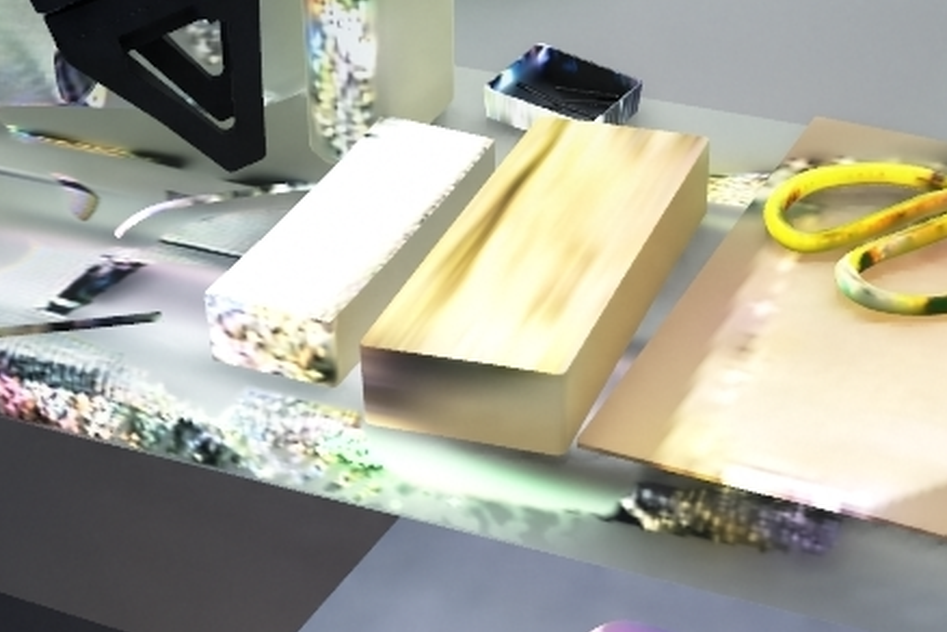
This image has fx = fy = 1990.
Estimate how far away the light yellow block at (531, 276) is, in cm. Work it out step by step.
True span ≈ 7.7 cm
Edge pixels: (449, 229), (633, 336)
Span in the image = √((633 − 449)² + (336 − 229)²) = 213 px
Depth = focal length × true span / span in the image = 1990 × 7.7 / 213 = 71.9 cm
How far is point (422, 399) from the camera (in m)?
0.666
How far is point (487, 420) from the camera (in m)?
0.663
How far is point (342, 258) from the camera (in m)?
0.718
